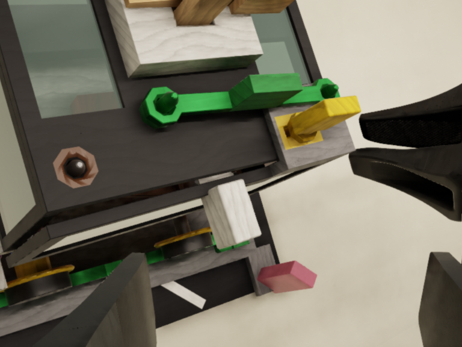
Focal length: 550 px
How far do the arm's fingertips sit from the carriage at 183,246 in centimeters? 25.6
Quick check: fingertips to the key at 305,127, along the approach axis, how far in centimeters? 12.5
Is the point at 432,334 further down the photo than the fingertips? yes
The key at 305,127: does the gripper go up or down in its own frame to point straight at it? down
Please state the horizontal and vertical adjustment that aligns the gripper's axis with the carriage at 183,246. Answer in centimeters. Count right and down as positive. [-7.0, 13.0]
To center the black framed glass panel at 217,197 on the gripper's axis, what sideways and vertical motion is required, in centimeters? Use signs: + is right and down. [-3.0, 3.4]
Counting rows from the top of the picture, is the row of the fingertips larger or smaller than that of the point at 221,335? smaller
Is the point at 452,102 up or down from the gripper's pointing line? down
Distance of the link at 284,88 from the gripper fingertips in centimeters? 12.2
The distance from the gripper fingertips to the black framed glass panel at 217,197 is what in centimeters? 11.3
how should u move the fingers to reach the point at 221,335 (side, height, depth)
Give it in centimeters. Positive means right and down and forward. [-5.2, 22.9, 23.2]
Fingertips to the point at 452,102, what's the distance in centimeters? 23.1
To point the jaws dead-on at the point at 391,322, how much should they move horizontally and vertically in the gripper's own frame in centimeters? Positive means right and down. [10.4, 29.2]
